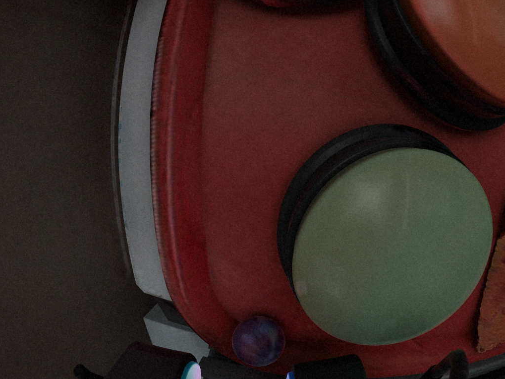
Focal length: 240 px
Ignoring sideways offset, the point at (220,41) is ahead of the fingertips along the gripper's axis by four centimetres.
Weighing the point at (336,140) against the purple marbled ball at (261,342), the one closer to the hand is the purple marbled ball at (261,342).
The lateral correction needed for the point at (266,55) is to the right.
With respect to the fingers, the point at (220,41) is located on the left.
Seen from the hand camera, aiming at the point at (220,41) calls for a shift up.
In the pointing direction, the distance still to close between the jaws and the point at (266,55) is three centimetres.
